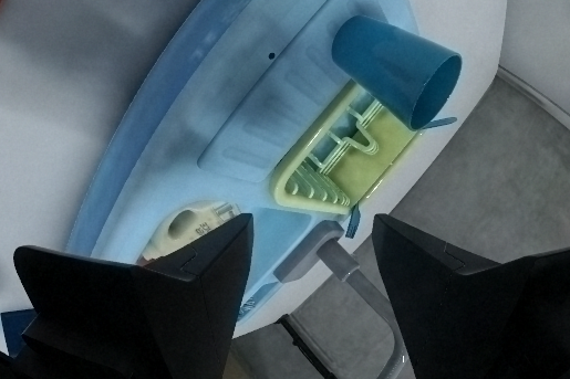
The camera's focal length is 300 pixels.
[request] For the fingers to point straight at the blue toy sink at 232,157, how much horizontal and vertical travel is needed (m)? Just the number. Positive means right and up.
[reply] (-0.037, +0.015)
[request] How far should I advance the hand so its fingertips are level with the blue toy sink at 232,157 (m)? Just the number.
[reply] 0.043
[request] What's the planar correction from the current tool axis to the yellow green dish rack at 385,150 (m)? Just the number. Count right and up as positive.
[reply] (+0.087, -0.020)
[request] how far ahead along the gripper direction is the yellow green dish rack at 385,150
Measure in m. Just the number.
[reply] 0.192
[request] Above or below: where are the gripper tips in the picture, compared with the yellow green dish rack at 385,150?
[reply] below
